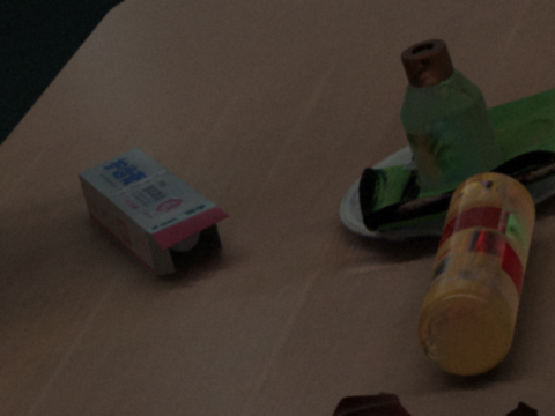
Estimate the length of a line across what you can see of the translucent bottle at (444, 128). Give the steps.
Real span ≈ 6.4 cm
Edges: (408, 141), (489, 114)
Span in pixels = sqrt((489 - 408)^2 + (141 - 114)^2) = 85 px
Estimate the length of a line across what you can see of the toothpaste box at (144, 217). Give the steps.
Real span ≈ 7.5 cm
Edges: (121, 244), (180, 178)
Span in pixels = sqrt((180 - 121)^2 + (244 - 178)^2) = 89 px
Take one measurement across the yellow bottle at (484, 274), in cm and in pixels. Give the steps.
Real span ≈ 6.0 cm
Edges: (433, 265), (522, 282)
Span in pixels = sqrt((522 - 433)^2 + (282 - 265)^2) = 91 px
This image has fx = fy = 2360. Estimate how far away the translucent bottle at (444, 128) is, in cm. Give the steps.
Depth = focal length * real span / span in pixels = 2360 * 6.4 / 85 = 177.7 cm
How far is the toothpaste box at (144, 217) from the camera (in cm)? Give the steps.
Depth = focal length * real span / span in pixels = 2360 * 7.5 / 89 = 198.9 cm
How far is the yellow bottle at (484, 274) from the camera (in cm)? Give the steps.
Depth = focal length * real span / span in pixels = 2360 * 6.0 / 91 = 155.6 cm
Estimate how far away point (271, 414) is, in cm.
156.2
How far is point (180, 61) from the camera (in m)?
2.328
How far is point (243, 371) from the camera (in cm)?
163.6
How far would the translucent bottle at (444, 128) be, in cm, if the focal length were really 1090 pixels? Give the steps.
Depth = focal length * real span / span in pixels = 1090 * 6.4 / 85 = 82.1 cm
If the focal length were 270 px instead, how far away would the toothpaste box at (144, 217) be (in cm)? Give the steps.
Depth = focal length * real span / span in pixels = 270 * 7.5 / 89 = 22.8 cm
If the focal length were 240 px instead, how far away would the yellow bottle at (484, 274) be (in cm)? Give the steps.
Depth = focal length * real span / span in pixels = 240 * 6.0 / 91 = 15.8 cm
